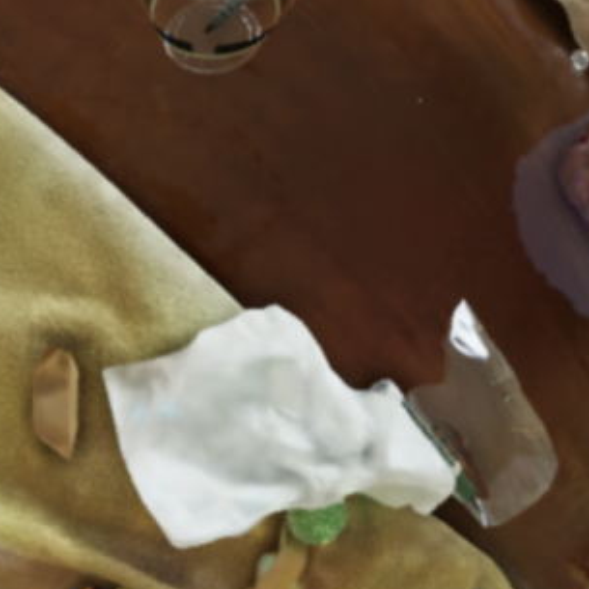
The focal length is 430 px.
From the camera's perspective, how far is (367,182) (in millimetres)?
260

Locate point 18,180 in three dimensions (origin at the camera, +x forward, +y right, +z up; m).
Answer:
(0.209, -0.154, 0.074)

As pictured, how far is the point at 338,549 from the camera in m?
0.262

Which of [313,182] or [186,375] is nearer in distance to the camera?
[186,375]

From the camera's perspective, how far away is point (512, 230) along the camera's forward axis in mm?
284

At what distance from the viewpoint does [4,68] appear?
208 mm

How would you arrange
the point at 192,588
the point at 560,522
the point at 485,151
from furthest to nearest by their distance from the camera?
the point at 560,522 > the point at 485,151 > the point at 192,588

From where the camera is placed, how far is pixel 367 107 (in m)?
0.257

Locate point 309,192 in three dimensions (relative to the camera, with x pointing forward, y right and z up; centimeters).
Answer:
(25.3, 0.9, 6.1)

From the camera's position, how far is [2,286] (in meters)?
0.209

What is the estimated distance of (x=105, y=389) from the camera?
0.739ft

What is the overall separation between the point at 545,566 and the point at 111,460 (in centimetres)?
42.6

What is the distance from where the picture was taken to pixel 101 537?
0.224 m

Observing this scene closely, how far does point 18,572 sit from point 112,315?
0.629 ft

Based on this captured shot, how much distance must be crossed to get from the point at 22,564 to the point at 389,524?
0.865ft

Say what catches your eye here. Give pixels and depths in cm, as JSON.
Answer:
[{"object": "plastic bag", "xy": [491, 468], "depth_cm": 24.5}, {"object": "curved tan strip", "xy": [288, 566], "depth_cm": 23.5}, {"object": "white tissue", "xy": [313, 437], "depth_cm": 21.2}]

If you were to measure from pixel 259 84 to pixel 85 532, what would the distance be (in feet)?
0.968

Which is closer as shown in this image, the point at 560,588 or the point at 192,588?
the point at 192,588
